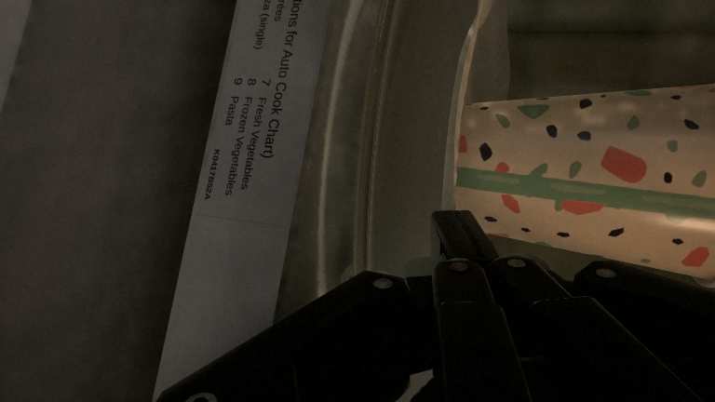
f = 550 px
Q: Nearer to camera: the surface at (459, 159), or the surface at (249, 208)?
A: the surface at (249, 208)
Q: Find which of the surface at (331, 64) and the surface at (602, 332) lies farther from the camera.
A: the surface at (331, 64)
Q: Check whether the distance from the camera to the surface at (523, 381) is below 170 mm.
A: yes
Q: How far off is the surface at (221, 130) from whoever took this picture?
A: 146 mm
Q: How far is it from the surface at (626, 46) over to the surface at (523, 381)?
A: 382 mm
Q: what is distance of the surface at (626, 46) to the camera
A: 395 mm
